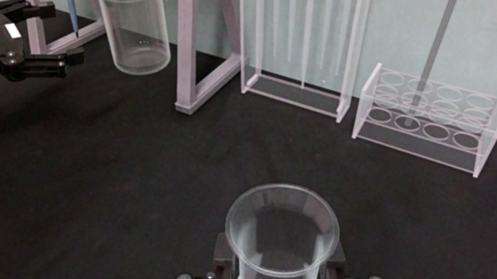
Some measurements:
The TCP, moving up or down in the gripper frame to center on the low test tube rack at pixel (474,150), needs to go 9 centimeters down.
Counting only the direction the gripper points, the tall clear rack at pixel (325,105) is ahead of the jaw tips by 39 centimeters.
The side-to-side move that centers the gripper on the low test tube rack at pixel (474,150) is 24 centimeters to the right.
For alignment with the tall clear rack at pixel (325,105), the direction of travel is right.
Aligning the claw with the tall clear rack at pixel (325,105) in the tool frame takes 8 centimeters to the right and 7 centimeters down.
